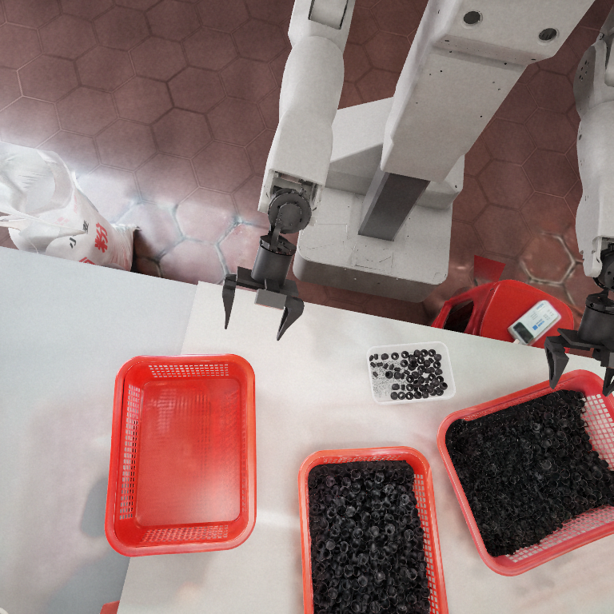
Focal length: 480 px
**Question:** Point (431, 282) — depth in m? Tell me briefly.
**Answer:** It's roughly 1.56 m from the lens.

**Question:** Point (334, 193) — depth in m? Tell me briefly.
**Answer:** It's roughly 1.62 m from the lens.

**Question:** The empty red basket at pixel (189, 430) — depth in m? Tell me briefly.
**Answer:** It's roughly 0.97 m from the lens.

**Question:** Point (564, 491) — depth in m? Tell me briefly.
**Answer:** It's roughly 0.99 m from the lens.

**Question:** Point (328, 181) — depth in m? Tell me briefly.
**Answer:** It's roughly 1.59 m from the lens.

